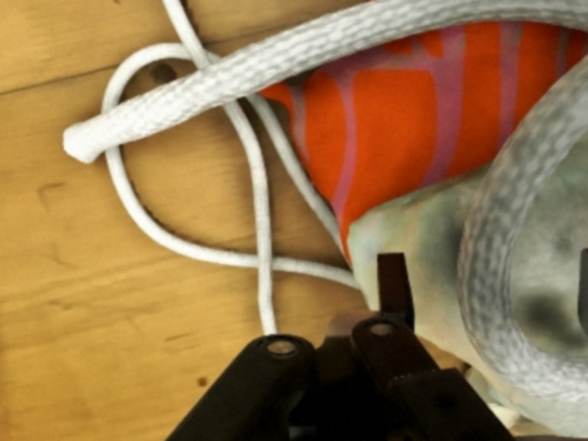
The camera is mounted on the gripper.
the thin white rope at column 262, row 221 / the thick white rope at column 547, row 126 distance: 13 centimetres
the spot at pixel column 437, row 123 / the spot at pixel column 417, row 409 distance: 13 centimetres
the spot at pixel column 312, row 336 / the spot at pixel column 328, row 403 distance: 16 centimetres
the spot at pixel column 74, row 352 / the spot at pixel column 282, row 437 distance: 20 centimetres
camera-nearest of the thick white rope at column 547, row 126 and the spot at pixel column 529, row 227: the thick white rope at column 547, row 126
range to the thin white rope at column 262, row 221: 25 centimetres
